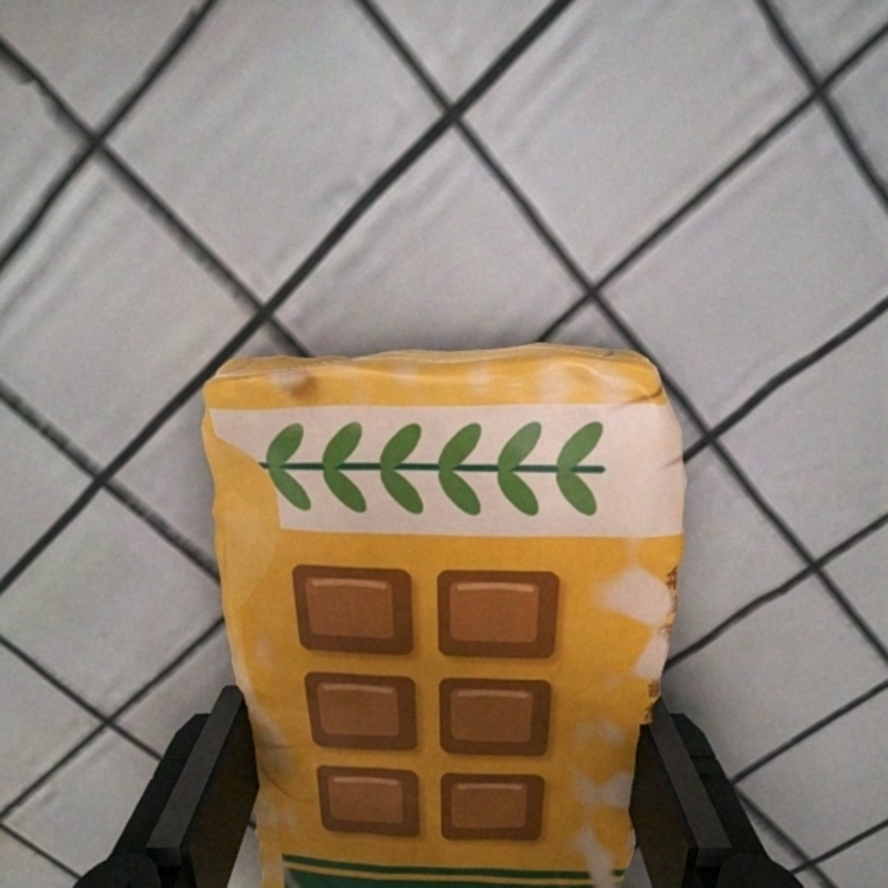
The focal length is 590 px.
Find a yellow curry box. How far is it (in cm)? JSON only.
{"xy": [412, 738], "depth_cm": 11.5}
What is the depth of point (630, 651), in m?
0.107
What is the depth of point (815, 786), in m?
0.145
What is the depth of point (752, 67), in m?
0.097
